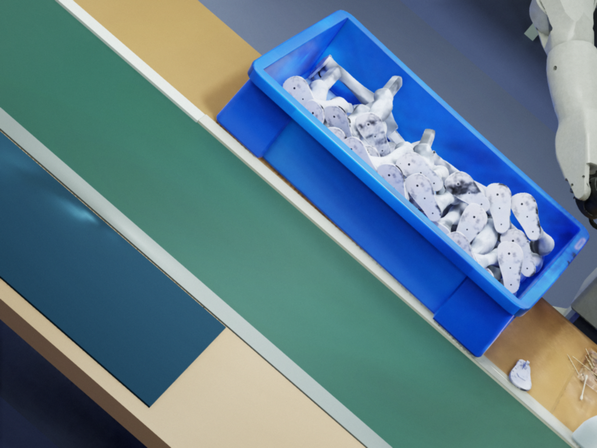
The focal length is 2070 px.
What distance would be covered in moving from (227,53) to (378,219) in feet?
1.70

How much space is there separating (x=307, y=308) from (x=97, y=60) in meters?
0.61

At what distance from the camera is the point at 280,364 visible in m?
3.37

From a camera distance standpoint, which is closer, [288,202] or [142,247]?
[142,247]

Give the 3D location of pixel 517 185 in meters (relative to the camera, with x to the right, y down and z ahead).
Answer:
(0.437, -0.076, 4.118)

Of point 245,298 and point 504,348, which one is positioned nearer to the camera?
point 245,298

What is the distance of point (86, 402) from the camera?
424.4 centimetres

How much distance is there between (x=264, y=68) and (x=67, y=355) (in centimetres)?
90.7

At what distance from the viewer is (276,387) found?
3.32 m

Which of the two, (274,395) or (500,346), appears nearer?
(274,395)

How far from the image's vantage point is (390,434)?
11.253ft

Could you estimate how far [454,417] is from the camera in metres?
3.59

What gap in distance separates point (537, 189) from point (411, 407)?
0.75m

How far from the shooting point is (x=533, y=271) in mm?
3862

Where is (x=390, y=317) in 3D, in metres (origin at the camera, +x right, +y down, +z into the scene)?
(0.164, 0.167, 3.707)

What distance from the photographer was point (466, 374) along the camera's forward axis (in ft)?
12.21

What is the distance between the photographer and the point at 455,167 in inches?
163.55

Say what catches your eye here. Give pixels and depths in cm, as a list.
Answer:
- leg (423, 192): 380.0 cm
